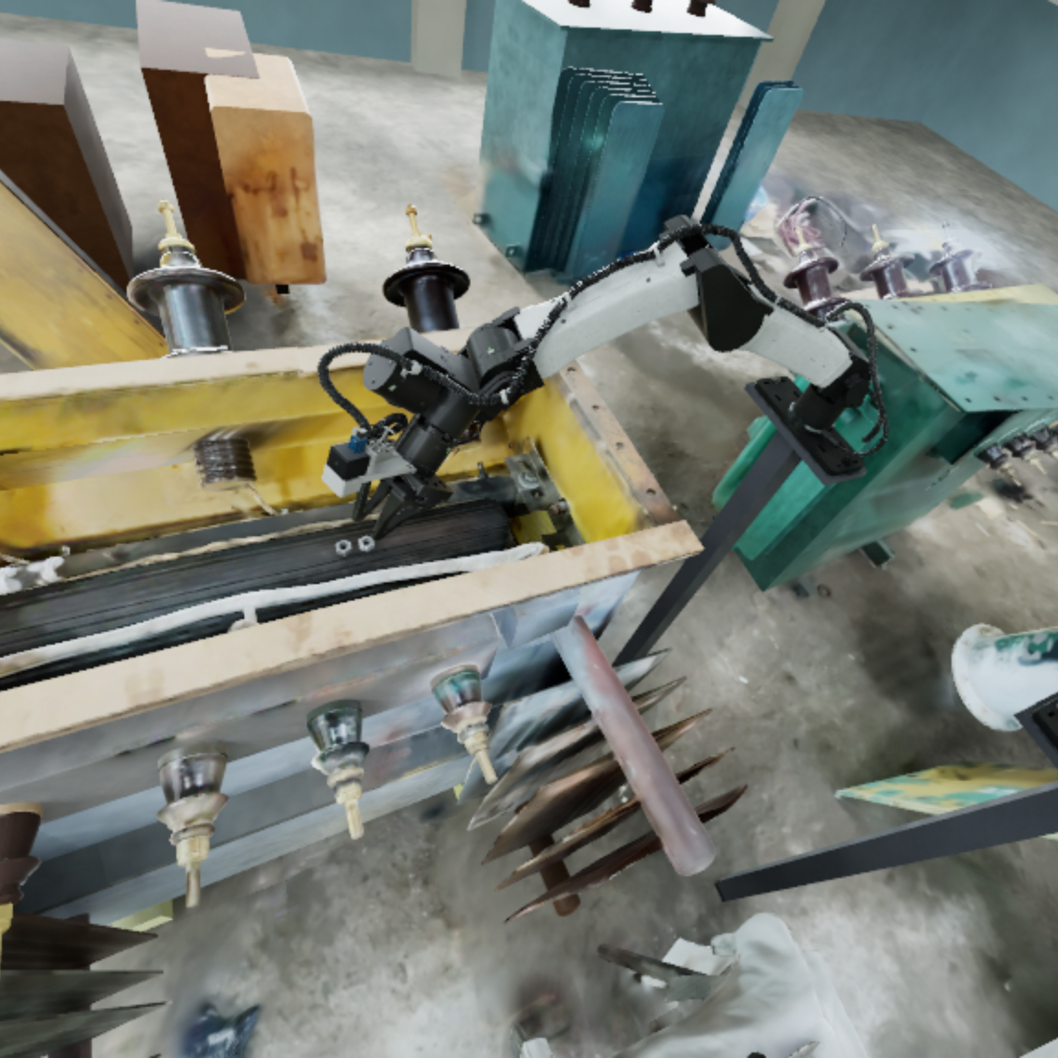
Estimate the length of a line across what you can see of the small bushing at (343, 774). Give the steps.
Actual size ≈ 11.9 cm
Endpoints: (331, 701), (355, 839)
Size in pixels = √((355 - 331)² + (839 - 701)²) = 140 px
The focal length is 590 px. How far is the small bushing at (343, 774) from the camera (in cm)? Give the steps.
Depth = focal length · actual size / size in pixels = 590 · 11.9 / 140 = 50.1 cm
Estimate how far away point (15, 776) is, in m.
0.445
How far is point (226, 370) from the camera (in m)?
0.676
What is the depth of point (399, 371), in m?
0.576
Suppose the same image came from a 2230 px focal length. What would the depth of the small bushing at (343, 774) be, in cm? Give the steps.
Depth = focal length · actual size / size in pixels = 2230 · 11.9 / 140 = 189.6 cm
